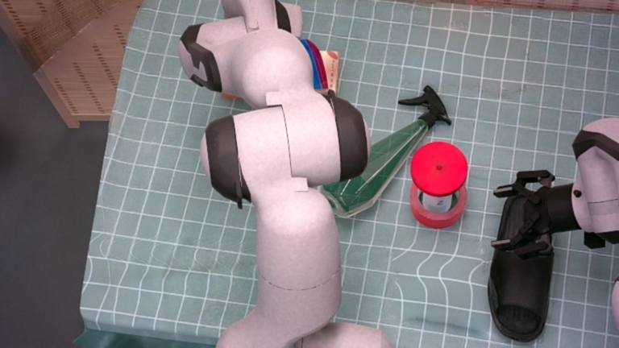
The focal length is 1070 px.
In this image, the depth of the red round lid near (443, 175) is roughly 1.81 m.
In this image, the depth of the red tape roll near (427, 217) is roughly 1.91 m.
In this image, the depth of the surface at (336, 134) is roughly 1.34 m.
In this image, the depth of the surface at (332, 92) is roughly 1.38 m.
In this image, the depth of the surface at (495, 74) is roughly 2.06 m.
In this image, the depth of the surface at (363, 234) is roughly 1.95 m.
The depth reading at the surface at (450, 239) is 1.94 m.
